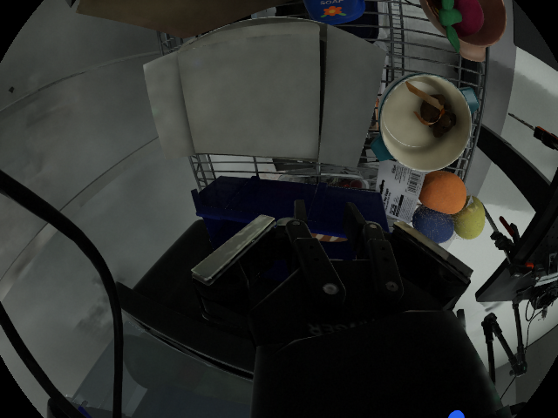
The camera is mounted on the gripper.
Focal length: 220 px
Estimate depth: the white cardboard box near (234,79). Answer in m. A rough figure will do. Leave out the unit.
0.17
Estimate depth: the plush beet toy near (453,37). Answer in m. A rough figure will do. Leave out the unit.
0.12
Estimate depth: the spot at (132,41). Answer in m. A rough figure will do. Leave out the unit.
0.64
Estimate depth: the spot at (91,341). Answer in m. A rough figure will do. Leave out the unit.
0.57
Estimate depth: the spot at (204,62). Answer in m. A rough figure will do. Leave out the unit.
0.16
